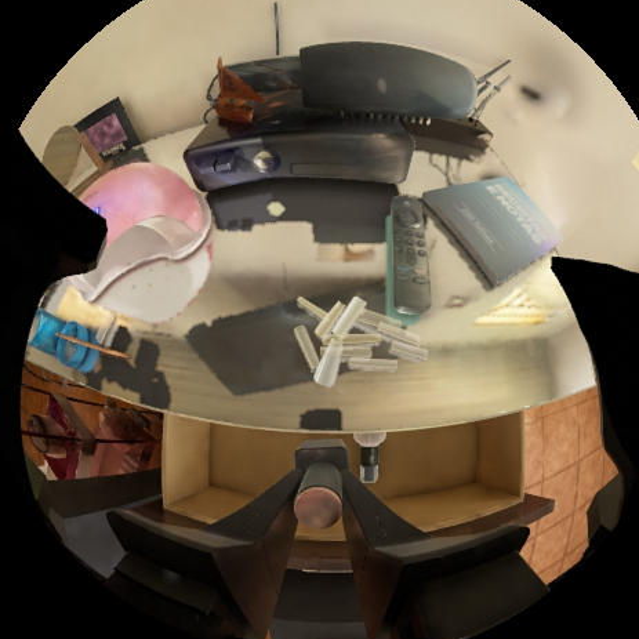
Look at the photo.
Tell me the distance between the camera and the paperback book @ (489, 207). Answer in mm. Leave out the unit. Answer: 252
What's the front-to-back distance from point (238, 395) to point (505, 479), relative to the camera in mm? Leave out the unit. Answer: 30
Looking at this photo, what's the depth of point (461, 122) in mm? Leave out the unit. Answer: 313
Checking: how far is point (533, 214) from the paperback book @ (489, 207) in mm? Leave out the unit. Answer: 98
Which one's further back, point (376, 75) or point (533, 214)? Answer: point (533, 214)
How far into the scene is point (381, 273), counting from the camera in mm? Leave out the unit. Answer: 232
If I'm looking through this camera, how far away is point (200, 287) in mm? Leave out the unit. Answer: 235
